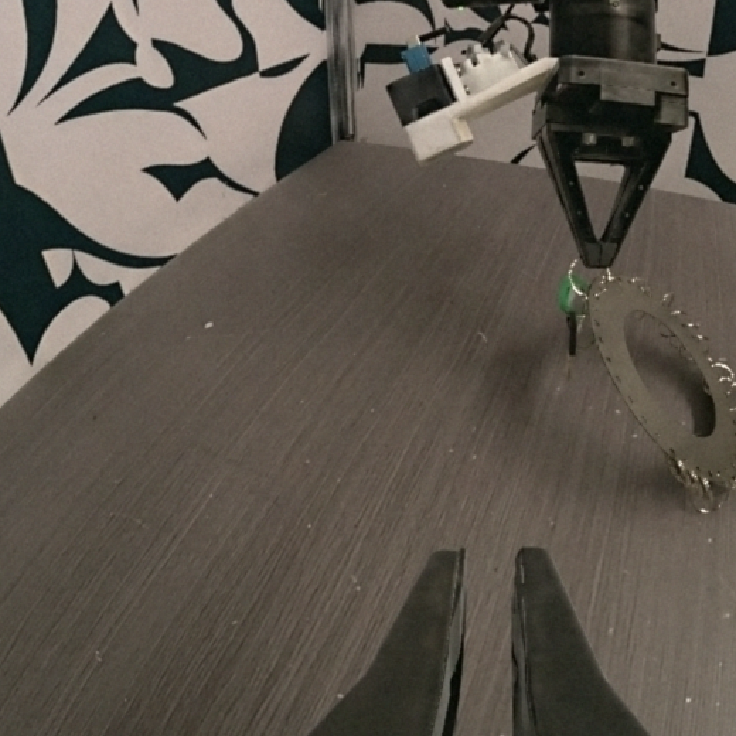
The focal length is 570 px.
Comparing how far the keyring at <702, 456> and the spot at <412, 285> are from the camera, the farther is the spot at <412, 285>.
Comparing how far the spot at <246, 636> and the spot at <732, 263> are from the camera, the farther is the spot at <732, 263>.
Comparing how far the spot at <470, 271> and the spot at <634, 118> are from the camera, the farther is the spot at <470, 271>.
